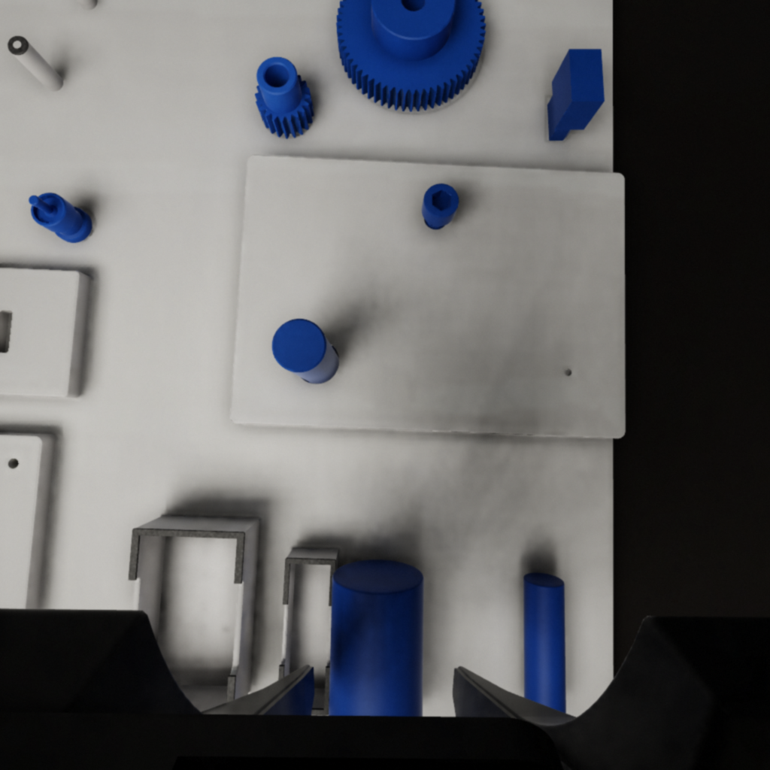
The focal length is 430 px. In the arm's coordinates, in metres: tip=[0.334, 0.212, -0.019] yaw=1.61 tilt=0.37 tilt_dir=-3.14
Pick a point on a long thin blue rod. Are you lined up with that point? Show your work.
Long thin blue rod: at (544, 623)
Where the gripper would land: (382, 630)
Error right in the image ≈ 0.058 m
Error up in the image ≈ 0.010 m
Image right, in the arm's axes = (cos(yaw), sin(yaw)) = (cos(1.61), sin(1.61)) = (-0.039, 0.999)
Image up, in the arm's axes = (-sin(yaw), cos(yaw)) = (-0.999, -0.039)
Move = error right · image right + error up · image up = 0.058 · (-0.039, 0.999) + 0.010 · (-0.999, -0.039) = (-0.012, 0.058) m
Target = tip + move = (0.334, 0.212) + (-0.012, 0.058) = (0.322, 0.270) m
Length of the move = √((-0.012)² + 0.058²) = 0.059 m
Lined up (within 0.02 m)? 0.059 ≥ 0.02, so no
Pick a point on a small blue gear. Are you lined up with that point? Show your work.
Small blue gear: at (288, 98)
Where the gripper would land: (382, 630)
Error right in the image ≈ -0.040 m
Error up in the image ≈ 0.207 m
Image right, in the arm's axes = (cos(yaw), sin(yaw)) = (cos(1.61), sin(1.61)) = (-0.039, 0.999)
Image up, in the arm's axes = (-sin(yaw), cos(yaw)) = (-0.999, -0.039)
Move = error right · image right + error up · image up = -0.040 · (-0.039, 0.999) + 0.207 · (-0.999, -0.039) = (-0.205, -0.048) m
Target = tip + move = (0.334, 0.212) + (-0.205, -0.048) = (0.129, 0.164) m
Length of the move = √((-0.205)² + (-0.048)²) = 0.211 m
Lined up (within 0.02 m)? 0.211 ≥ 0.02, so no
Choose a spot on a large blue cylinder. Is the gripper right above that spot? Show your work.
Large blue cylinder: at (365, 619)
Where the gripper would land: (382, 630)
Error right in the image ≈ -0.006 m
Error up in the image ≈ 0.019 m
Image right, in the arm's axes = (cos(yaw), sin(yaw)) = (cos(1.61), sin(1.61)) = (-0.039, 0.999)
Image up, in the arm's axes = (-sin(yaw), cos(yaw)) = (-0.999, -0.039)
Move = error right · image right + error up · image up = -0.006 · (-0.039, 0.999) + 0.019 · (-0.999, -0.039) = (-0.019, -0.007) m
Target = tip + move = (0.334, 0.212) + (-0.019, -0.007) = (0.315, 0.205) m
Length of the move = √((-0.019)² + (-0.007)²) = 0.02025 m
Lined up (within 0.02 m)? 0.02025 ≥ 0.02, so no
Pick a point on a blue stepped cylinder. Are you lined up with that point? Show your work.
Blue stepped cylinder: at (69, 229)
Where the gripper would land: (382, 630)
Error right in the image ≈ -0.128 m
Error up in the image ≈ 0.156 m
Image right, in the arm's axes = (cos(yaw), sin(yaw)) = (cos(1.61), sin(1.61)) = (-0.039, 0.999)
Image up, in the arm's axes = (-sin(yaw), cos(yaw)) = (-0.999, -0.039)
Move = error right · image right + error up · image up = -0.128 · (-0.039, 0.999) + 0.156 · (-0.999, -0.039) = (-0.151, -0.134) m
Target = tip + move = (0.334, 0.212) + (-0.151, -0.134) = (0.183, 0.078) m
Length of the move = √((-0.151)² + (-0.134)²) = 0.202 m
Lined up (within 0.02 m)? 0.202 ≥ 0.02, so no
